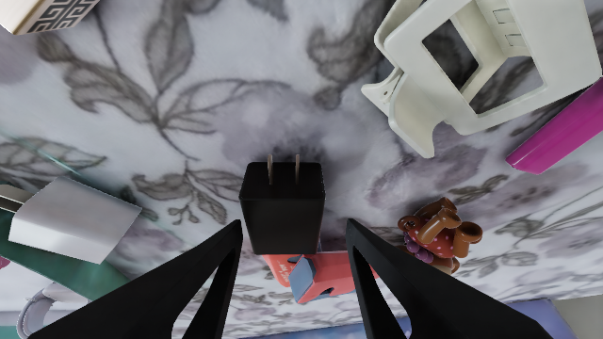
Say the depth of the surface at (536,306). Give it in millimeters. The depth is 278 mm.
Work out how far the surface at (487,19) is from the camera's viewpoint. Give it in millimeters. The depth is 71 mm.
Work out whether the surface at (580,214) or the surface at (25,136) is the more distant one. It would be the surface at (580,214).
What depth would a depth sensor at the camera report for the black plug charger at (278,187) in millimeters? Depth: 98 mm.
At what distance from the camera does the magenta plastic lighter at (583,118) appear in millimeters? I'd say 89 mm.
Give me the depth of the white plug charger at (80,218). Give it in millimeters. The camera is 108 mm from the white plug charger at (80,218).
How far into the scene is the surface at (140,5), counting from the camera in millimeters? 69 mm, roughly.
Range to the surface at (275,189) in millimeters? Close to 97 mm.
